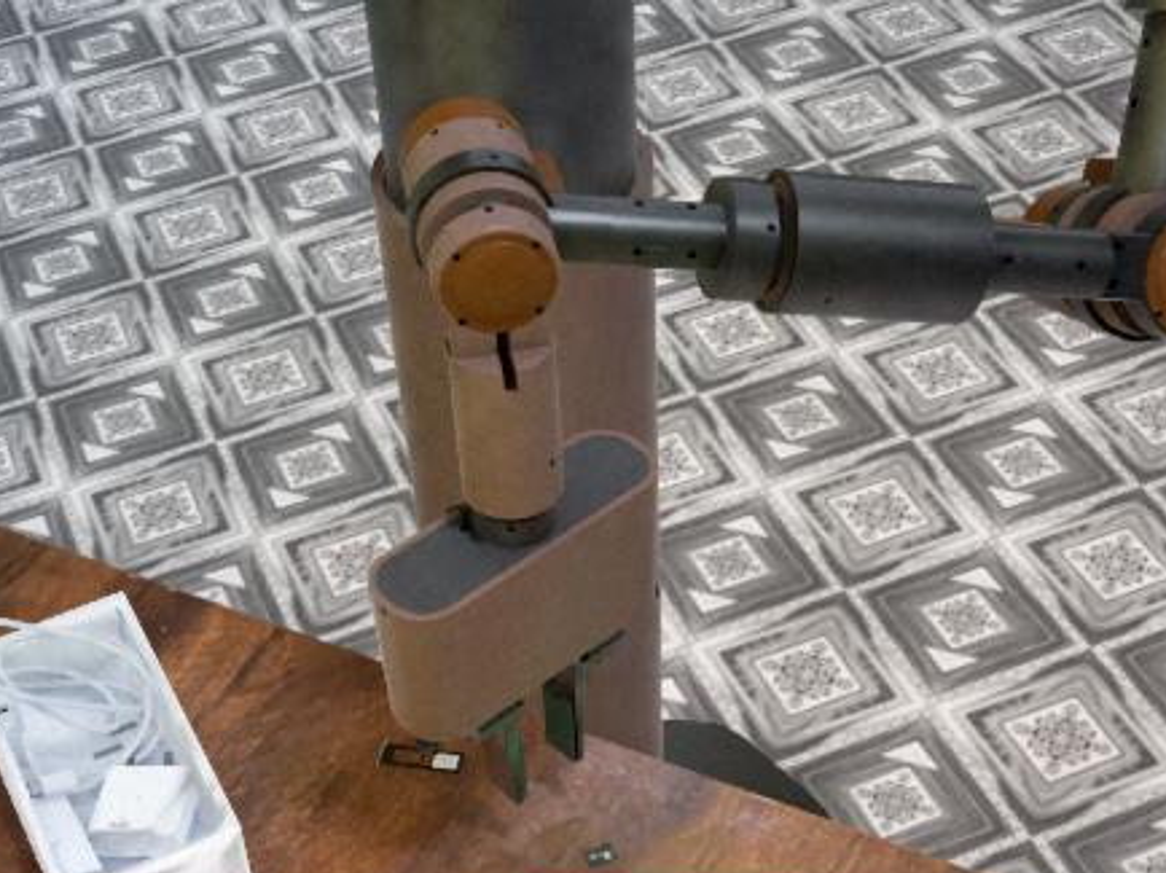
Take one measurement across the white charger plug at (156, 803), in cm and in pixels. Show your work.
Actual size ≈ 4.8 cm
Endpoints: (97, 803), (195, 803)
Apparent size = 195 − 97 = 98 px
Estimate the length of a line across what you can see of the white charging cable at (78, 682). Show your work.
Actual size ≈ 7.1 cm
Endpoints: (13, 714), (136, 654)
Apparent size = √((136 − 13)² + (714 − 654)²) = 137 px
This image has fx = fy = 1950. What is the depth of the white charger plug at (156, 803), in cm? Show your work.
Distance from the camera = focal length × actual size / apparent size = 1950 × 4.8 / 98 = 95.5 cm
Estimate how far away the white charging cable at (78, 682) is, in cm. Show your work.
Distance from the camera = focal length × actual size / apparent size = 1950 × 7.1 / 137 = 101.1 cm
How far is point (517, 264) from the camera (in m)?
0.744
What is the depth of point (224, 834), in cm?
93.8
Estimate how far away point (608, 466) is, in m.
0.873
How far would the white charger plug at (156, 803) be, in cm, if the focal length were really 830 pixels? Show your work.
Distance from the camera = focal length × actual size / apparent size = 830 × 4.8 / 98 = 40.7 cm
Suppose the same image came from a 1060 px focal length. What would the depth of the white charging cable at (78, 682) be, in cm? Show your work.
Distance from the camera = focal length × actual size / apparent size = 1060 × 7.1 / 137 = 54.9 cm
